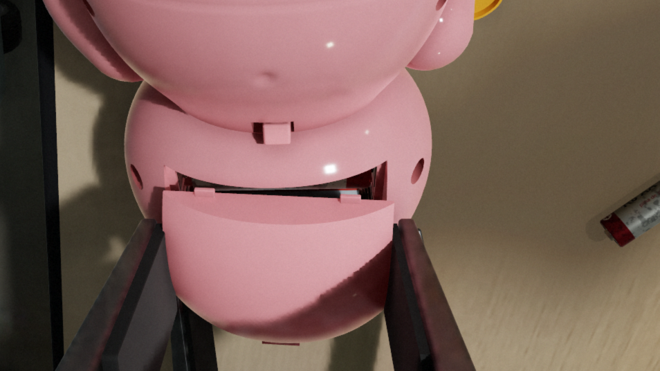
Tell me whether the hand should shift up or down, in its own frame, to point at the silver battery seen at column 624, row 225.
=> Down.
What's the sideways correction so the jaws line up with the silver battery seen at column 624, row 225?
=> Right: 14.0 centimetres.
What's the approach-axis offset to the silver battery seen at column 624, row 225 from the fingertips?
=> 8.8 centimetres.
